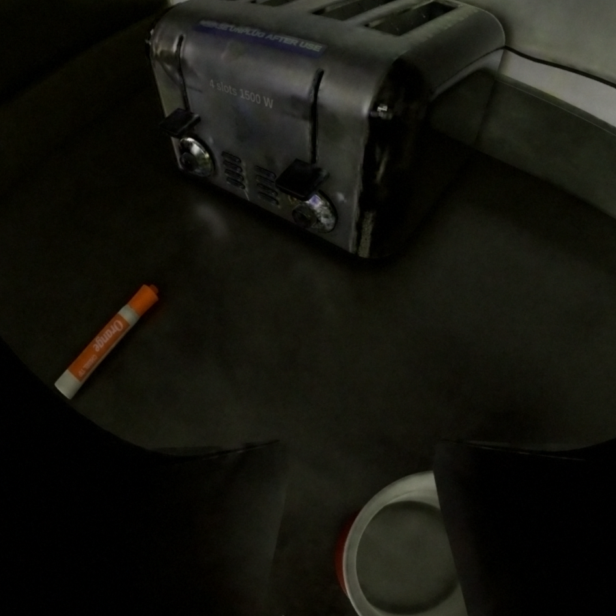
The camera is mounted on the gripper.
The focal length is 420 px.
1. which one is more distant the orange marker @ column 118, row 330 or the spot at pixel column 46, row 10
The spot at pixel column 46, row 10.
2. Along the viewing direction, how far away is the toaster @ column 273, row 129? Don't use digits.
Three hundred five millimetres.
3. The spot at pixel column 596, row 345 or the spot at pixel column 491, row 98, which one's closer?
The spot at pixel column 596, row 345.
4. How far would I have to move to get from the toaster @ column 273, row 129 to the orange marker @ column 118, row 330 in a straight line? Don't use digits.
Two hundred two millimetres.
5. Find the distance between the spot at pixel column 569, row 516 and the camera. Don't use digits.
Thirty-eight millimetres.
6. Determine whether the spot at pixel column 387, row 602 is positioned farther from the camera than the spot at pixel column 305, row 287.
No.
